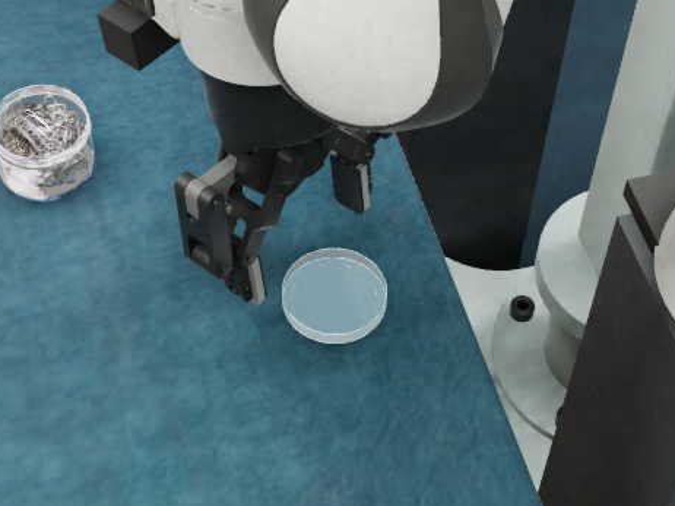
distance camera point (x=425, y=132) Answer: 139.2 cm.
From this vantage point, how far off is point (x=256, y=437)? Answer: 81.8 cm.
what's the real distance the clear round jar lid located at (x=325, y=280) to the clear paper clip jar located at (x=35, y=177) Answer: 18.0 cm.
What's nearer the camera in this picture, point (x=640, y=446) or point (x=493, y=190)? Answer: Point (x=640, y=446).
